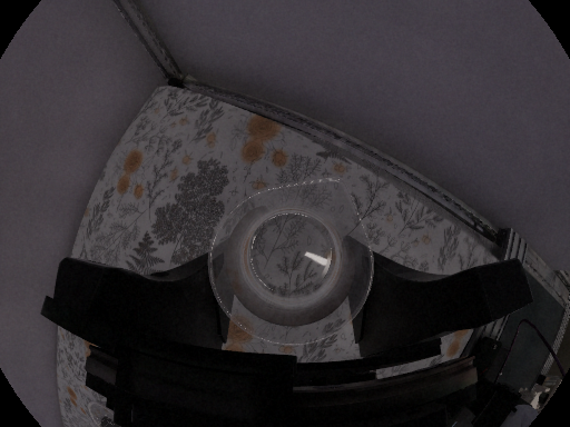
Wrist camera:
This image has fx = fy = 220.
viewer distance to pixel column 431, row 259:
10.7 inches
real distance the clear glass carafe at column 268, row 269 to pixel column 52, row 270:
16.6 inches
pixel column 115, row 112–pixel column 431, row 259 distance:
21.9 inches
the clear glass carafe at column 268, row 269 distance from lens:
8.6 inches
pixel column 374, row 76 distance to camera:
7.7 inches
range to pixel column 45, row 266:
8.8 inches
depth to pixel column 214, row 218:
11.3 inches
